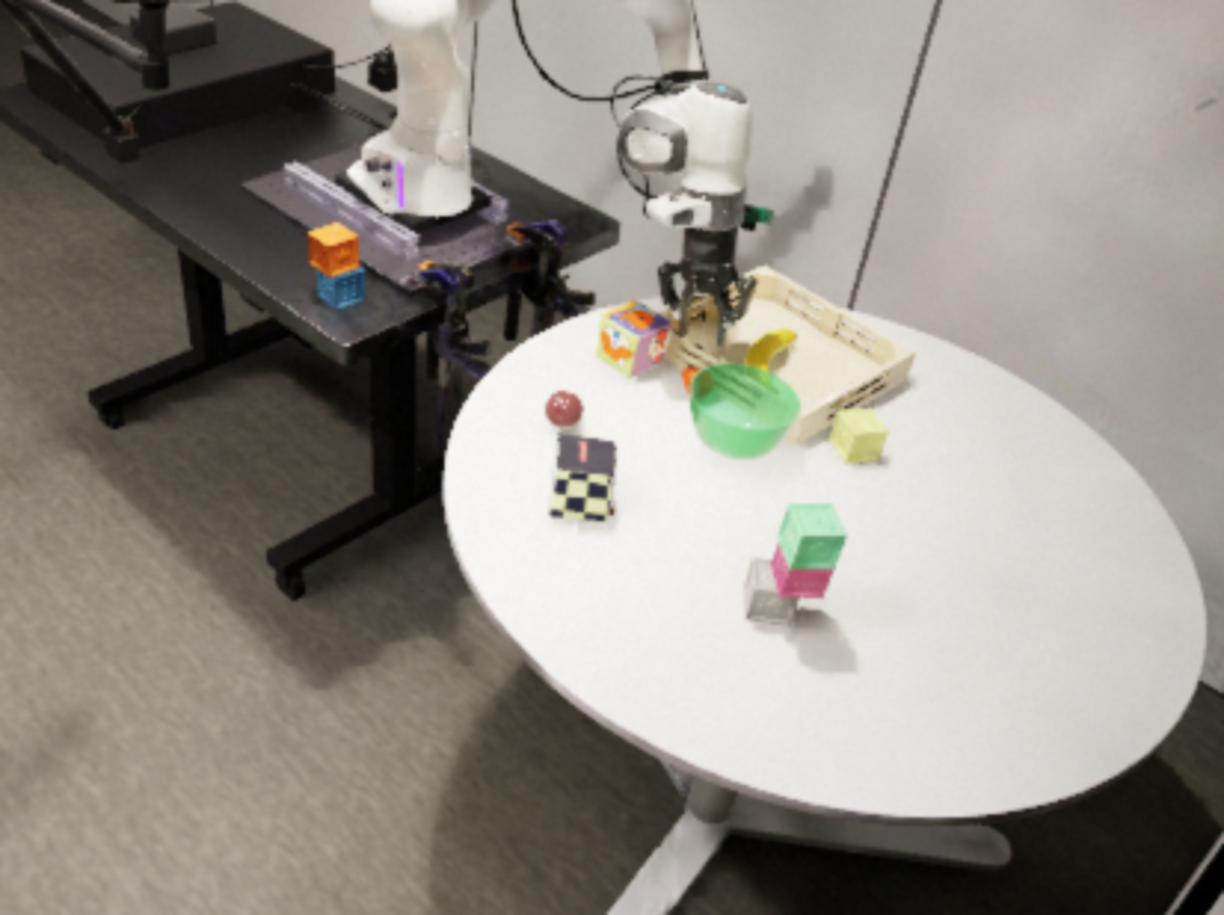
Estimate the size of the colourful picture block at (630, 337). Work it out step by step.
Physical size ≈ 11.3 cm
Endpoints: (601, 320), (664, 358)
Size in pixels = sqrt((664 - 601)^2 + (358 - 320)^2) = 74 px
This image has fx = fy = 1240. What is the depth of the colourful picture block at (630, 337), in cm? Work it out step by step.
Distance from the camera = focal length * physical size / size in pixels = 1240 * 11.3 / 74 = 189.4 cm
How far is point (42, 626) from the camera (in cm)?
227.3
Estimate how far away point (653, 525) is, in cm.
157.7
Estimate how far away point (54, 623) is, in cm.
228.2
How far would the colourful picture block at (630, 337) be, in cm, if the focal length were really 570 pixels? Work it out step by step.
Distance from the camera = focal length * physical size / size in pixels = 570 * 11.3 / 74 = 87.0 cm
